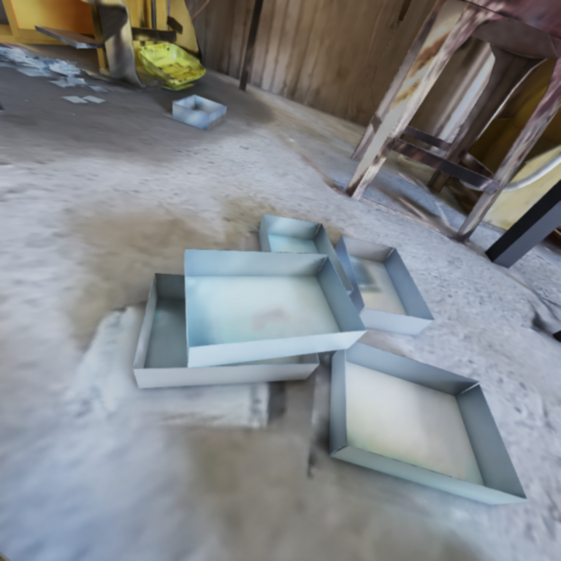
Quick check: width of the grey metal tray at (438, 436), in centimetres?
I'd estimate 14.1 centimeters.
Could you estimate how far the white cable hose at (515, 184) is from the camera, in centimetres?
I'd estimate 83.0 centimeters.
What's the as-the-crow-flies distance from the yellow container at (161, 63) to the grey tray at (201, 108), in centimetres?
It comes to 39.2 centimeters.
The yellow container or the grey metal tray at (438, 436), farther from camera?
The yellow container is further.
